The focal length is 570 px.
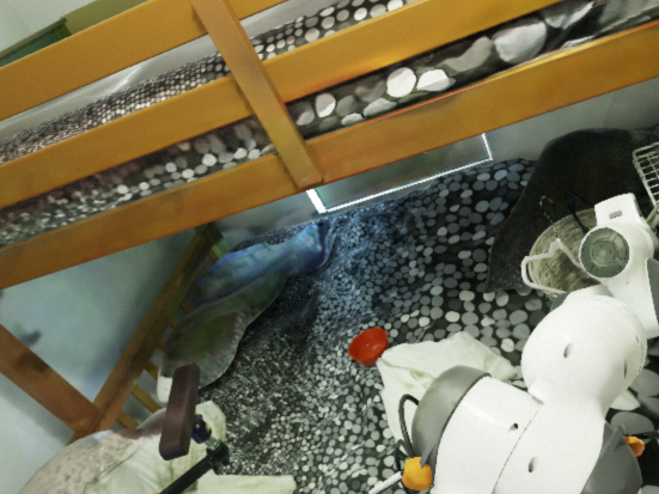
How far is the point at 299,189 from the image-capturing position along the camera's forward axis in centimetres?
114.9

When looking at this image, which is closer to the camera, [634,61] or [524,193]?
[634,61]

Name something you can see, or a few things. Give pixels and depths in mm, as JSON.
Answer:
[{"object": "blue pillow", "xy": [232, 266], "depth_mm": 2336}]

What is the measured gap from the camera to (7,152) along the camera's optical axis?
50.26 inches

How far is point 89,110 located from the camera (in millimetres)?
1203

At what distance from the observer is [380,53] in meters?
0.950

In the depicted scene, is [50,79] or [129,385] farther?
[129,385]

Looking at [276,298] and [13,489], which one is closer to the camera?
[13,489]

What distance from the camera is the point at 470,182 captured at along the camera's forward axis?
2.075 meters

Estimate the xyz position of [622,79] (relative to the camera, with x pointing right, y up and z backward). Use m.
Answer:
(0.492, 0.282, -0.890)

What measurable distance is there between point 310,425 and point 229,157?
0.782 m

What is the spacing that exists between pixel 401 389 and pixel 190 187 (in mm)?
665

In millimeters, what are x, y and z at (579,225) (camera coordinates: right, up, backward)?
(593, 52, -1269)

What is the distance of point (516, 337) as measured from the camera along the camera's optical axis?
4.680 feet

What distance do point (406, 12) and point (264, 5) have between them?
0.224 metres

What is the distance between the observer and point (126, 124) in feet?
3.710

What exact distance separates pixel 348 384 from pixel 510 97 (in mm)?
935

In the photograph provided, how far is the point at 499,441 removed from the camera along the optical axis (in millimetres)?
470
